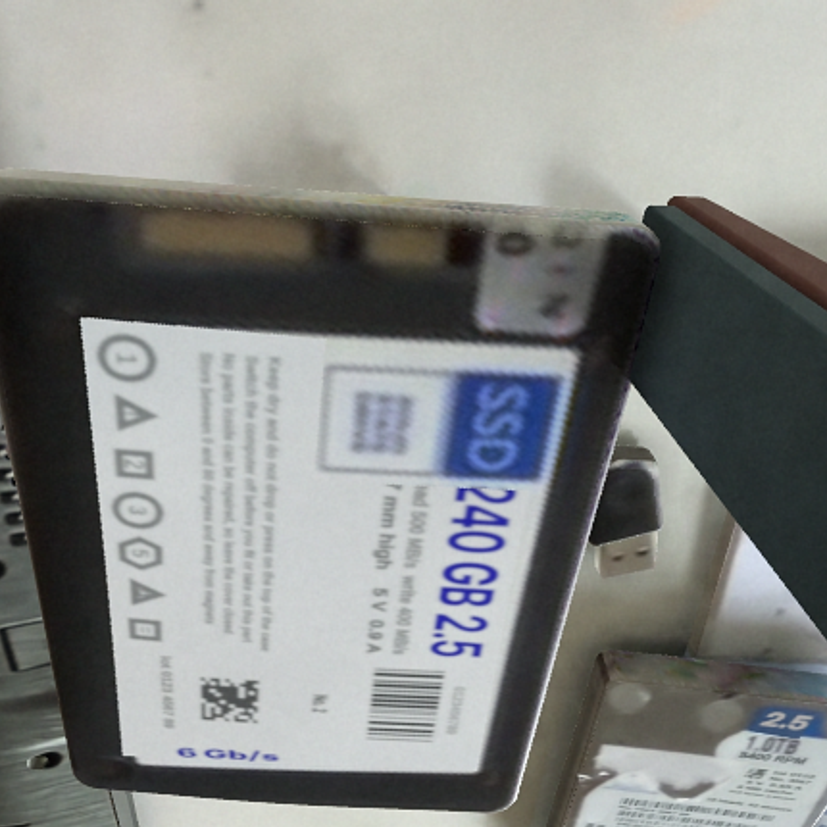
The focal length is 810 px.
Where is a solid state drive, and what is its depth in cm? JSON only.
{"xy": [324, 627], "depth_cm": 11.6}
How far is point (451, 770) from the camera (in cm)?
13.2
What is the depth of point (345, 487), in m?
0.104
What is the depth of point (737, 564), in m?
0.202
